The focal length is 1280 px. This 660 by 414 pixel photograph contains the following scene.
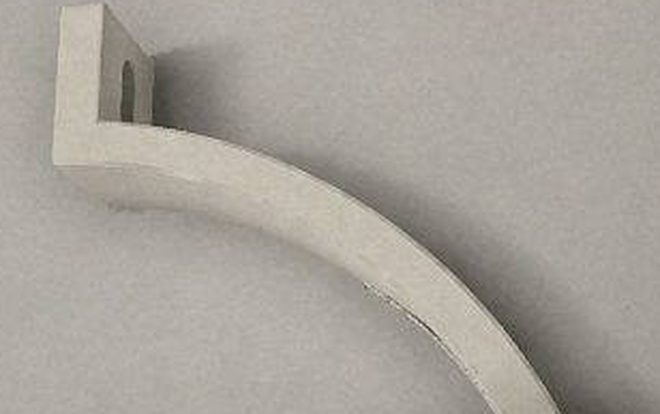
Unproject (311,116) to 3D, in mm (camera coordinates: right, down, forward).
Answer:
(-2, -11, 158)

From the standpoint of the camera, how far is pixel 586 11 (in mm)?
156

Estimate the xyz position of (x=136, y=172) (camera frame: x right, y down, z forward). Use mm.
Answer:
(-21, -4, 139)

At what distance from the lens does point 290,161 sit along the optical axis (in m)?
0.157

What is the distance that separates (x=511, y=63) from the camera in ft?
0.511

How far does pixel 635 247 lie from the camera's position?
148mm

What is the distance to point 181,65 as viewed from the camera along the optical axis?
0.162 metres

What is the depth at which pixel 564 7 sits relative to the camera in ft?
0.514

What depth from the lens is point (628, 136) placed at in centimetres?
15.1

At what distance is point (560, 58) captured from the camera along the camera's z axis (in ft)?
0.509

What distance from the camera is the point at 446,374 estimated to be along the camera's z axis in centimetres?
14.8
